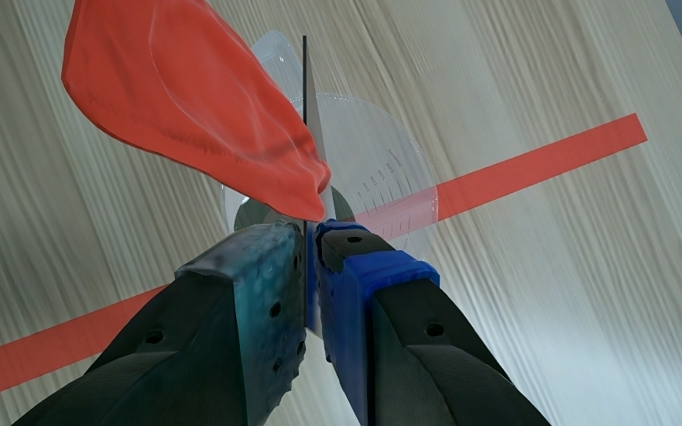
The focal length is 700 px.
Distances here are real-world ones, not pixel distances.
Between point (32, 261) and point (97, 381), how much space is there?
303 mm

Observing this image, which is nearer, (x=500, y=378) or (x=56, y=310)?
(x=500, y=378)

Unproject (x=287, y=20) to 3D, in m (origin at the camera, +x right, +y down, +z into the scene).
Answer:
(-0.031, -0.110, 0.405)

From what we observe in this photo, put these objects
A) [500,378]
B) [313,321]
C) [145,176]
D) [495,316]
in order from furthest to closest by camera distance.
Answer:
1. [495,316]
2. [145,176]
3. [313,321]
4. [500,378]

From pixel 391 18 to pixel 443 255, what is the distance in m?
0.145

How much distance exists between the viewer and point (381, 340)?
3.47 inches

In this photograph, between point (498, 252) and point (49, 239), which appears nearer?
point (49, 239)

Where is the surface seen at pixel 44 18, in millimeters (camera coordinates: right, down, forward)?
(-154, -101, 370)

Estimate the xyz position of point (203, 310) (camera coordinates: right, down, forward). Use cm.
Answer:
(-1.6, 1.2, 8.5)

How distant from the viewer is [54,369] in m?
0.338

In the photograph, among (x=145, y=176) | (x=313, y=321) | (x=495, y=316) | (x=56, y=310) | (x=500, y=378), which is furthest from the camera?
(x=495, y=316)

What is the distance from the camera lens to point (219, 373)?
90mm

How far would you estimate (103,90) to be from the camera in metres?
0.050

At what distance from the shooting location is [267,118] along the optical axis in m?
0.081

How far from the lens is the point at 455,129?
1.373ft

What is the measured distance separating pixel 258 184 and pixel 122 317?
0.988ft

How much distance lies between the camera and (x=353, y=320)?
0.095 meters

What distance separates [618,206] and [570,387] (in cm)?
11.8

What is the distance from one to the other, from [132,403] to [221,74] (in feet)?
0.109

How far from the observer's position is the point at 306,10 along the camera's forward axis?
16.11 inches

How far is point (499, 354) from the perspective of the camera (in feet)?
1.302

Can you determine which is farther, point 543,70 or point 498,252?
point 543,70

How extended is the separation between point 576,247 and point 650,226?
0.057 m
